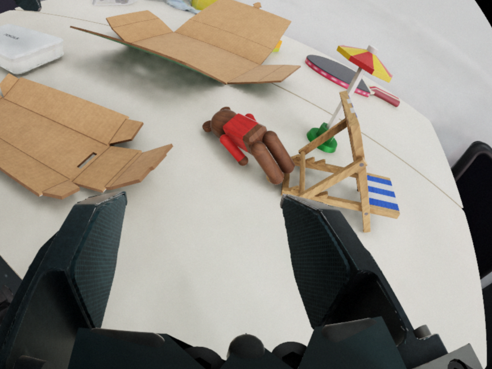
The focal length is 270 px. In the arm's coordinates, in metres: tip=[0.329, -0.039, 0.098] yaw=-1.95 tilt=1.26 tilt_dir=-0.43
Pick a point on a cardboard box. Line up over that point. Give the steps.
Cardboard box: at (5, 132)
Spot straight below the gripper: (178, 280)
Offset right in the image ~ -0.180 m
Offset up in the image ~ 0.123 m
Image right, in the arm's axes = (cos(yaw), sin(yaw)) = (cos(-1.95), sin(-1.95)) = (-0.370, -0.929)
Image up, in the arm's axes = (-sin(yaw), cos(yaw)) = (0.929, -0.370)
Move = offset right * image right + offset up * image up = -0.180 * (-0.370, -0.929) + 0.123 * (0.929, -0.370) = (0.181, 0.122) m
Goal = tip + move = (0.329, -0.039) + (0.181, 0.122) = (0.510, 0.083) m
Distance to move = sqrt(0.181**2 + 0.122**2) = 0.218 m
Lined up already (within 0.02 m)? 0.218 >= 0.02, so no
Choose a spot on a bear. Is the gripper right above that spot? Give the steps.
Bear: at (247, 127)
Spot straight below the gripper: (178, 280)
Offset right in the image ~ 0.047 m
Offset up in the image ~ 0.120 m
Image right, in the arm's axes = (cos(yaw), sin(yaw)) = (cos(-1.95), sin(-1.95)) = (-0.370, -0.929)
Image up, in the arm's axes = (-sin(yaw), cos(yaw)) = (0.929, -0.370)
Move = offset right * image right + offset up * image up = 0.047 * (-0.370, -0.929) + 0.120 * (0.929, -0.370) = (0.094, -0.088) m
Goal = tip + move = (0.329, -0.039) + (0.094, -0.088) = (0.423, -0.127) m
Distance to move = sqrt(0.094**2 + (-0.088)**2) = 0.129 m
Lined up (within 0.02 m)? 0.129 >= 0.02, so no
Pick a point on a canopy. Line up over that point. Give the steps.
Canopy: at (374, 68)
Spot straight below the gripper: (178, 280)
Offset right in the image ~ 0.158 m
Offset up in the image ~ 0.155 m
Image right, in the arm's axes = (cos(yaw), sin(yaw)) = (cos(-1.95), sin(-1.95)) = (-0.370, -0.929)
Image up, in the arm's axes = (-sin(yaw), cos(yaw)) = (0.929, -0.370)
Move = offset right * image right + offset up * image up = 0.158 * (-0.370, -0.929) + 0.155 * (0.929, -0.370) = (0.086, -0.204) m
Goal = tip + move = (0.329, -0.039) + (0.086, -0.204) = (0.415, -0.243) m
Distance to move = sqrt(0.086**2 + (-0.204)**2) = 0.221 m
Lined up already (within 0.02 m)? 0.221 >= 0.02, so no
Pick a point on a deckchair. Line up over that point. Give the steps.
Deckchair: at (372, 198)
Spot straight below the gripper: (178, 280)
Offset right in the image ~ 0.168 m
Offset up in the image ~ 0.071 m
Image right, in the arm's axes = (cos(yaw), sin(yaw)) = (cos(-1.95), sin(-1.95)) = (-0.370, -0.929)
Image up, in the arm's axes = (-sin(yaw), cos(yaw)) = (0.929, -0.370)
Move = offset right * image right + offset up * image up = 0.168 * (-0.370, -0.929) + 0.071 * (0.929, -0.370) = (0.004, -0.182) m
Goal = tip + move = (0.329, -0.039) + (0.004, -0.182) = (0.333, -0.221) m
Distance to move = sqrt(0.004**2 + (-0.182)**2) = 0.182 m
Lined up already (within 0.02 m)? 0.182 >= 0.02, so no
